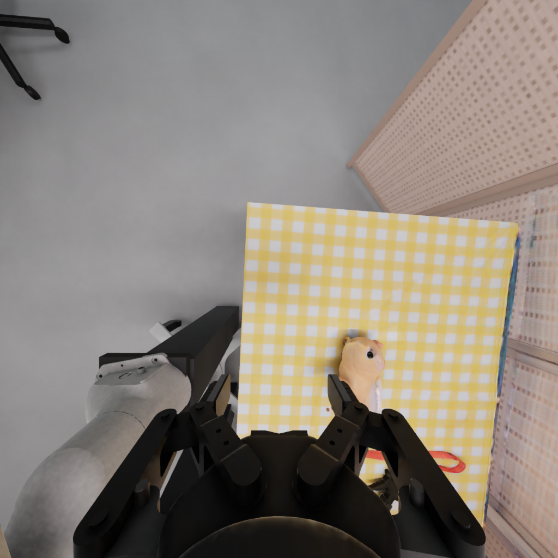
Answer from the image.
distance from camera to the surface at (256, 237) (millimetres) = 471
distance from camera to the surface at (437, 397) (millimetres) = 516
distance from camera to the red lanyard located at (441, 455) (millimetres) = 517
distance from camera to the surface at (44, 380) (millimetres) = 1148
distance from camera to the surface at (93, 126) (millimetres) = 1103
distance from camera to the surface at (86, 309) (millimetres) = 1144
